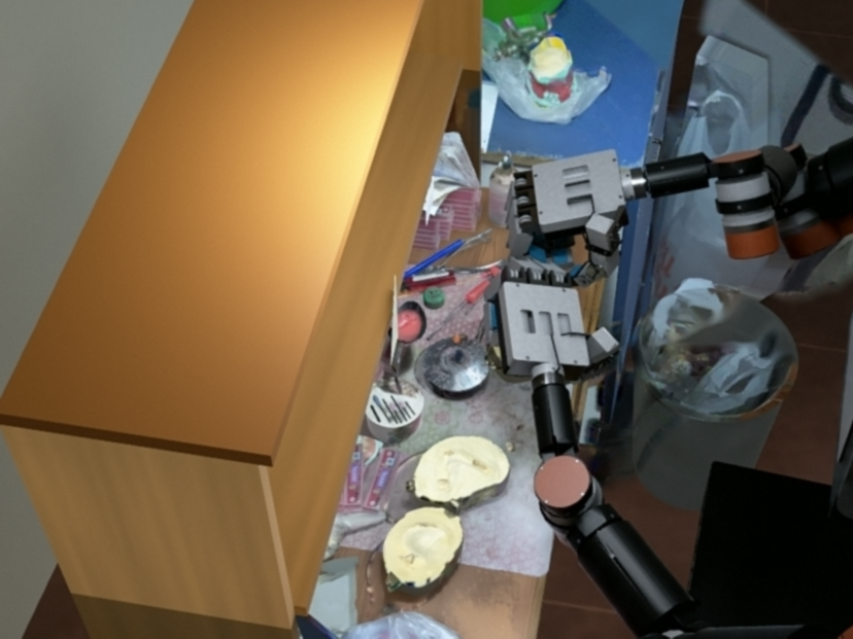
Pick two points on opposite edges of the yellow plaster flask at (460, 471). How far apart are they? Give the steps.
Physical size ≈ 13.4 cm
Edge pixels: (409, 492), (504, 454)
Size in pixels = √((504 − 409)² + (492 − 454)²) = 102 px
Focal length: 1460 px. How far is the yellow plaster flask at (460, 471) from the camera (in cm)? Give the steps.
Depth = focal length × physical size ÷ size in pixels = 1460 × 13.4 ÷ 102 = 191.8 cm
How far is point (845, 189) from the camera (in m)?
2.04
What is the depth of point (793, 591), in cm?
222.2
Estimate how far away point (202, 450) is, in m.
1.25
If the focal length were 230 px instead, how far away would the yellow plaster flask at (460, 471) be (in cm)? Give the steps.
Depth = focal length × physical size ÷ size in pixels = 230 × 13.4 ÷ 102 = 30.2 cm
